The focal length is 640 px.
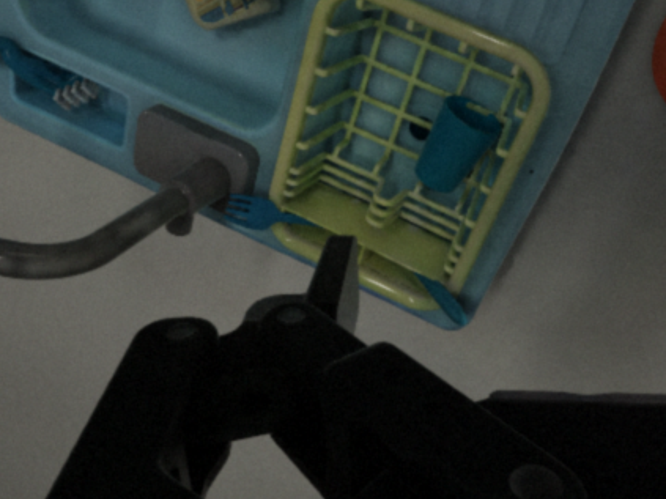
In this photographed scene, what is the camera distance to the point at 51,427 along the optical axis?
83.9 cm

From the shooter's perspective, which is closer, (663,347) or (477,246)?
(477,246)

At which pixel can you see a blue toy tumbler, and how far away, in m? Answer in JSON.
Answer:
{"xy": [433, 166], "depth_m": 0.399}

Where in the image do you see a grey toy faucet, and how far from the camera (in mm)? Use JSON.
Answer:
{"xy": [202, 158], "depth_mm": 419}

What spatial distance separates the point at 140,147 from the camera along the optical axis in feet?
1.436

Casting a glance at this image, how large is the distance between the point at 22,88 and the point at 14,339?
39.7 cm

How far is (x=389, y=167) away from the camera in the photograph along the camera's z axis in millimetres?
455

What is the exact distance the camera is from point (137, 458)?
0.086 m

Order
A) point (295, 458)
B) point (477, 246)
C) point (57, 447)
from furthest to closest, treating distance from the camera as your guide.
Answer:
point (57, 447), point (477, 246), point (295, 458)

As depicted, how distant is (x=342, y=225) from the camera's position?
0.424 m

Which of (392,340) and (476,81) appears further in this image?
(392,340)

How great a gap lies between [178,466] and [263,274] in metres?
0.501

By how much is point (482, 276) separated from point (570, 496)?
33.8 cm

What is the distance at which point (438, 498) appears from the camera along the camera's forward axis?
79 millimetres

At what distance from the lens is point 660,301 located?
46.0cm

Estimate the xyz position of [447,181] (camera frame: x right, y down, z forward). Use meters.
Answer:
(0.074, -0.044, 0.403)

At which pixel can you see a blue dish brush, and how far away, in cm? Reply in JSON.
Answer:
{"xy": [73, 92], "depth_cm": 46.3}

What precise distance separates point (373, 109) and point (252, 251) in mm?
206

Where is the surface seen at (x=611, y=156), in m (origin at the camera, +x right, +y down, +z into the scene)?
(0.195, -0.065, 0.427)

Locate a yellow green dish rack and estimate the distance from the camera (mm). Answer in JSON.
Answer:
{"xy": [377, 244], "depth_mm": 417}

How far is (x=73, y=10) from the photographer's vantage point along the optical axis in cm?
48.4
